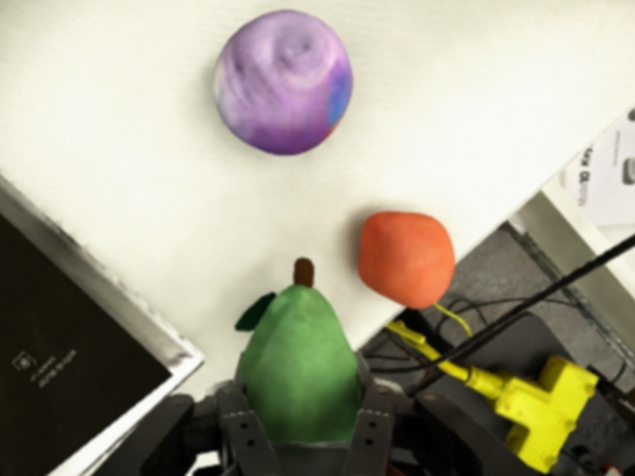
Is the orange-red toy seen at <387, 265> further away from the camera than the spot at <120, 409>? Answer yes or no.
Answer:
No.
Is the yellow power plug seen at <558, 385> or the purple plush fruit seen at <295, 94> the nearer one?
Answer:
The purple plush fruit.
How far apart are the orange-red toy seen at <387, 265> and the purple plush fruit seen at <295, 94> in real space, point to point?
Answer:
92 mm.
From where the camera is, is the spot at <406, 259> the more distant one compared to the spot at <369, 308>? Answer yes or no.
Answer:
No.
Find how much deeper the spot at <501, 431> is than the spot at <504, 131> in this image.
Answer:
194 mm.
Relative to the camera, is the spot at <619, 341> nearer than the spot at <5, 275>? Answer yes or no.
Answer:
No.
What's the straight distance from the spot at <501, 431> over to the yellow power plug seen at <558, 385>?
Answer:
87 mm.
